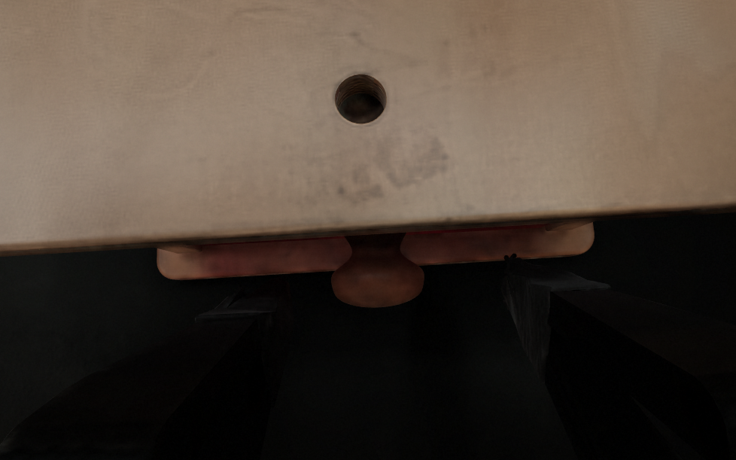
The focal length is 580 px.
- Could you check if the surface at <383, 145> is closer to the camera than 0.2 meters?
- Yes
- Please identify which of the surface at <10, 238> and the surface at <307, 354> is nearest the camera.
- Going with the surface at <10, 238>.
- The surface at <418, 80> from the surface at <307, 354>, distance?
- Roughly 0.126 meters in a straight line.
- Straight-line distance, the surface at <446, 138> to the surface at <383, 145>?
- Best guess: 0.011 meters.
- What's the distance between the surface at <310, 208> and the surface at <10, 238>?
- Estimated: 0.049 meters.
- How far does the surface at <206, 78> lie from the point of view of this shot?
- The camera is 0.098 meters from the surface at <206, 78>.
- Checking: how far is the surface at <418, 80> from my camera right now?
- It's 0.098 meters away.
